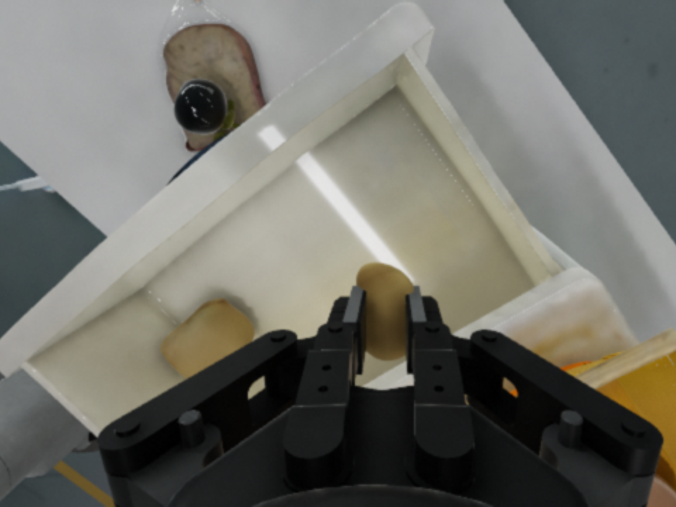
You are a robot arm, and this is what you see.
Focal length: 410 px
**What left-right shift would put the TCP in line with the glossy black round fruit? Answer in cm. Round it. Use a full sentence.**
The left-right offset of the glossy black round fruit with respect to the end effector is 21 centimetres to the left.

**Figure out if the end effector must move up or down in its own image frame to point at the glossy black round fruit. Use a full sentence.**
Judging by the wrist camera, the tool tip reaches alignment with the glossy black round fruit by moving up.

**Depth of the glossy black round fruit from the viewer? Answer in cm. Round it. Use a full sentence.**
The distance between the camera and the glossy black round fruit comes out to 47 centimetres.

